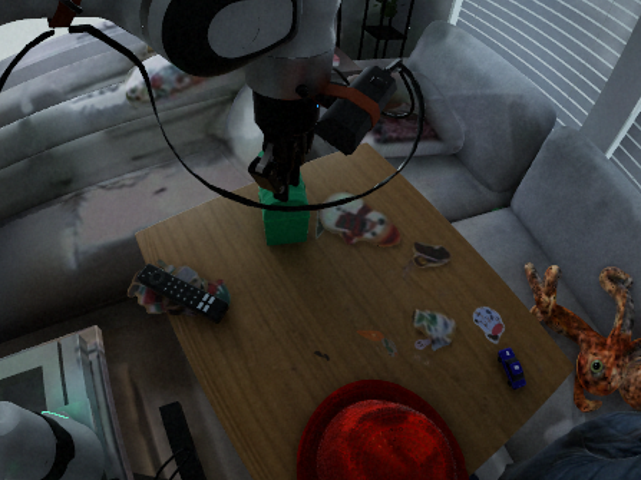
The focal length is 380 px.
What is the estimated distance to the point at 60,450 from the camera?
407 mm

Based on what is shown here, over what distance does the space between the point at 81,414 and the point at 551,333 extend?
4.432 ft

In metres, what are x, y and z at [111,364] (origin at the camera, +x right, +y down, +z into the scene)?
(-0.874, 0.499, 1.364)

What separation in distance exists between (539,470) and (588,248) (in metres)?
0.906

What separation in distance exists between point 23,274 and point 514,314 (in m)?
1.518

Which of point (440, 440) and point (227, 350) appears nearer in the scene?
point (440, 440)

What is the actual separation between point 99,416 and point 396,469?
59.7 centimetres

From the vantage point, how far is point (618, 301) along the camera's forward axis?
926mm

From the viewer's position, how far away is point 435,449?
34.1cm

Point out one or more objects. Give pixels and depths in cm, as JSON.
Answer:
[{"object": "snowman cutout", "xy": [360, 214], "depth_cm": 66.3}, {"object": "small dark cutout", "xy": [426, 251], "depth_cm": 62.4}]

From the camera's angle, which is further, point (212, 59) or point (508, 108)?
point (508, 108)

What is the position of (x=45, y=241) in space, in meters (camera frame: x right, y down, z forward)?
(-1.055, -0.020, 1.207)

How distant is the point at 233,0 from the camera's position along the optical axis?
8.37 inches

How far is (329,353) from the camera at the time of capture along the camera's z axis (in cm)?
50.5

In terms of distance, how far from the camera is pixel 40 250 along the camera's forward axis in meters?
1.182

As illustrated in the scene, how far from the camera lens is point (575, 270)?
1117 mm

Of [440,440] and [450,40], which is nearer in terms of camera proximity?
[440,440]

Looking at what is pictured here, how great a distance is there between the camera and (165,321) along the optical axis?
1.510m
